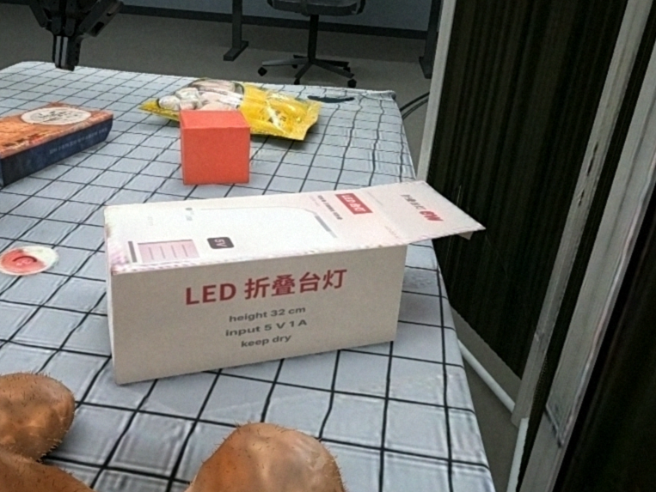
Operator: how far between the red-orange cube at <211, 136> and the spot at pixel <457, 77>
[1] 92 centimetres [2] 59 centimetres
Robot: 1
Operator: More than 210 centimetres between the camera and the spot at pixel <457, 77>?
[1] No [2] Yes
Robot: 1
Operator: Depth of the red-orange cube at <211, 136> from the viewer?
[1] 41 centimetres [2] 70 centimetres
Robot: 2
